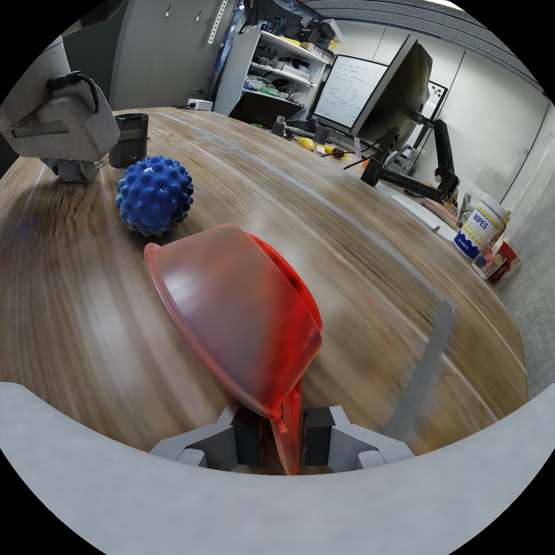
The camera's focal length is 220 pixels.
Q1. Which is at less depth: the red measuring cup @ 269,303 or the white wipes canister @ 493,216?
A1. Closer: the red measuring cup

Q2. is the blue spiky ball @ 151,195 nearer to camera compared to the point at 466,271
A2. yes

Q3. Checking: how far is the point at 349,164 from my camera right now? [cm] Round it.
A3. About 84 cm from the camera.

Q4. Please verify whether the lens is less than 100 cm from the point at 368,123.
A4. yes

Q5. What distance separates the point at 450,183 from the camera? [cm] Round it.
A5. Approximately 47 cm.

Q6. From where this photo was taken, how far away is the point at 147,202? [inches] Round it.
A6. The point at 147,202 sits about 5 in away.

